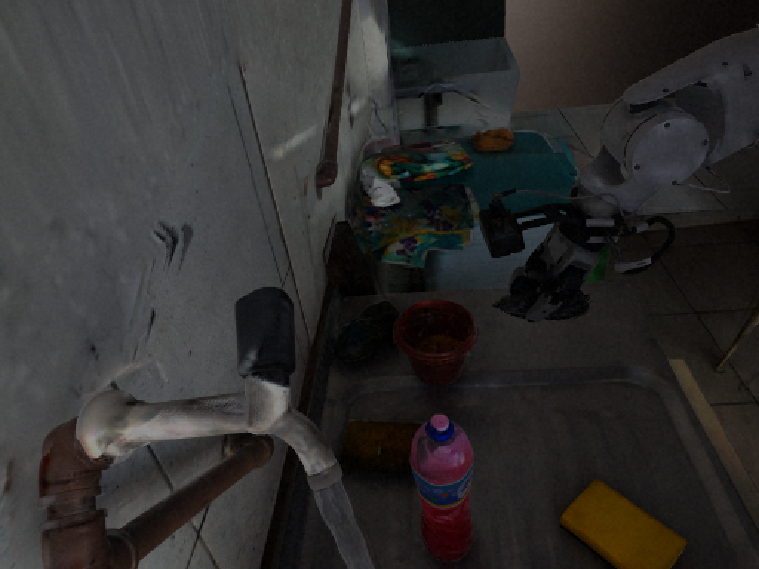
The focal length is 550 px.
Prompt: camera to the yellow sponge at (638, 538) distance pls
Response: 0.617 m

Prompt: For my lab report, what is the width of the black tap knob at (273, 344)?
Response: 0.027 m

Prompt: distance from camera to the brown pipe at (80, 479)?
Response: 0.264 m

Prompt: What depth does the camera see the white tap at (255, 411) at?
Response: 0.234 m

